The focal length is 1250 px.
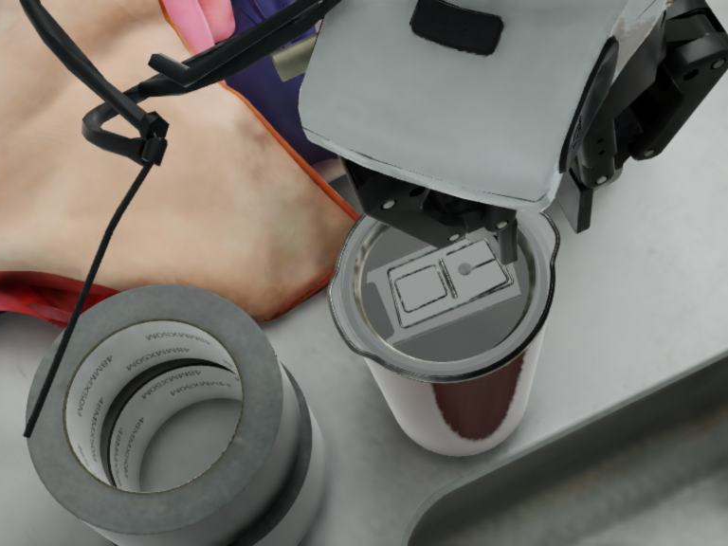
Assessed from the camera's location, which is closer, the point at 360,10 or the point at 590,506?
the point at 360,10

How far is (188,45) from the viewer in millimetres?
684

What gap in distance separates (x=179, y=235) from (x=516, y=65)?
37.2 centimetres

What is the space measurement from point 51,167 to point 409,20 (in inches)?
14.86

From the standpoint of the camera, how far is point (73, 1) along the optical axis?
65.6cm

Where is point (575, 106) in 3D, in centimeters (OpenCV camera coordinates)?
(4.7, -3.7, 27.7)

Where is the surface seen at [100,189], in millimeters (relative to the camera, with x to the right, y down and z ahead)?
(-130, -41, 618)

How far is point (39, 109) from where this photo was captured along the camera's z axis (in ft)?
2.117

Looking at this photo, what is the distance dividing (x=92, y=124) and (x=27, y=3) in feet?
0.117

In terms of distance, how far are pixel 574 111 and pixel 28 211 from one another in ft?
1.342

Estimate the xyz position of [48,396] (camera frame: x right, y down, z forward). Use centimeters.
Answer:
(-13.7, 5.4, 54.4)

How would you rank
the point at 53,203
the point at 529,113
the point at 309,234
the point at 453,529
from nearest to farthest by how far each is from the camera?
the point at 529,113 < the point at 53,203 < the point at 309,234 < the point at 453,529

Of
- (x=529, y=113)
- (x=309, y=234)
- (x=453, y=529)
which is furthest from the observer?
(x=453, y=529)

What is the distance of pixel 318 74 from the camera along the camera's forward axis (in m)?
0.289

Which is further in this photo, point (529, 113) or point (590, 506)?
point (590, 506)

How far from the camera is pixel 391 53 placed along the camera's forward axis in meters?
0.285

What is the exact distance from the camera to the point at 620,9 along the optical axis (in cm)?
27.8

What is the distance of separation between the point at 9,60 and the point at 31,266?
0.368 ft

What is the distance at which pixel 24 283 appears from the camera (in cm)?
65.4

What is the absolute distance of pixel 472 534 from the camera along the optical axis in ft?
2.415

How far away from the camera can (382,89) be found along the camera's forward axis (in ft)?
0.934

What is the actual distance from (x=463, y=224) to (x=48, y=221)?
0.855 ft
